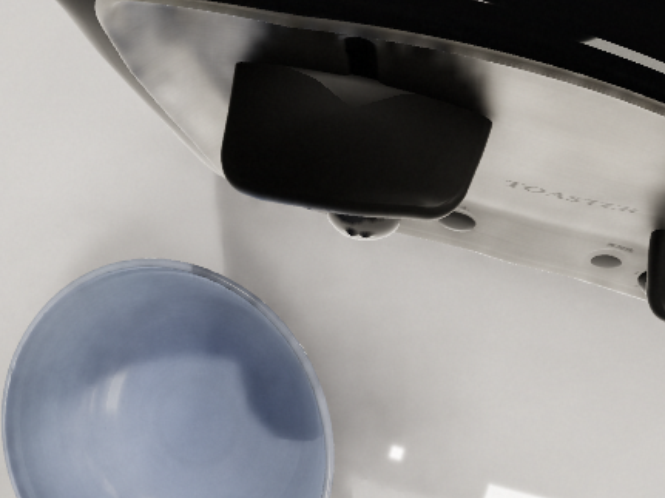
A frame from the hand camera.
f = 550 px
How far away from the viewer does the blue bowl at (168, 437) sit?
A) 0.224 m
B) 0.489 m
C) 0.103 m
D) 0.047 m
A
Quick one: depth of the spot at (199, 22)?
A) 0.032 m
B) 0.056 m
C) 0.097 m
C
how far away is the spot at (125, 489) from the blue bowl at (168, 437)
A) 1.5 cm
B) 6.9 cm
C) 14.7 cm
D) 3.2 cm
D
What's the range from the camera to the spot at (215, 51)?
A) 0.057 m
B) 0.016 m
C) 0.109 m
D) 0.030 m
C
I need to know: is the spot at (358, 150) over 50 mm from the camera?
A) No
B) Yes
B
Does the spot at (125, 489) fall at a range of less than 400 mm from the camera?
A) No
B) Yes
B
